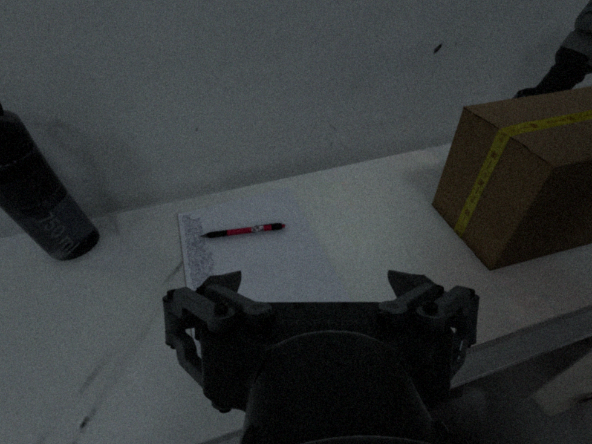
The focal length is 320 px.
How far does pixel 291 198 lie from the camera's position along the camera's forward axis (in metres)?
0.595

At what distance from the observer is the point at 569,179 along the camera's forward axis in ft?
1.176

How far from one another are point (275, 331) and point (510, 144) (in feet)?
1.298

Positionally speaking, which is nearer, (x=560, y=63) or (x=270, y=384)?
(x=270, y=384)

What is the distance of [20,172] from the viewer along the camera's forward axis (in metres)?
0.419

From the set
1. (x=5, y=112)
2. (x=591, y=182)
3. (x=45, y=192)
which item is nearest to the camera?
(x=591, y=182)

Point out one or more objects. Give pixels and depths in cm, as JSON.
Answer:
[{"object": "dark grey water bottle", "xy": [23, 198], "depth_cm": 43.4}, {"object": "brown cardboard box", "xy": [565, 199], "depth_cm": 38.5}]

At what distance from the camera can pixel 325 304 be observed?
14.0cm

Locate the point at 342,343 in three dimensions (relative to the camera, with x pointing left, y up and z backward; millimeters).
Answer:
(-12, -32, -85)

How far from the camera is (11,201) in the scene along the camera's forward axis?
0.430 meters

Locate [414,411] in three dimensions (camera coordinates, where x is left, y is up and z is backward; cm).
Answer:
(-2.5, -3.9, -6.7)

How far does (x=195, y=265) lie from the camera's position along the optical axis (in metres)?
0.492

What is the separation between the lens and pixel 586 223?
0.439 metres

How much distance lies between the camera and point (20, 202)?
0.435m

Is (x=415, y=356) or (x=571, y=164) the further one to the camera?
(x=571, y=164)

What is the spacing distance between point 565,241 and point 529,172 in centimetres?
17.6

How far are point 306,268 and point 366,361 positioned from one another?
401 mm

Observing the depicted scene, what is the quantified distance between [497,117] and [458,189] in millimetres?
117
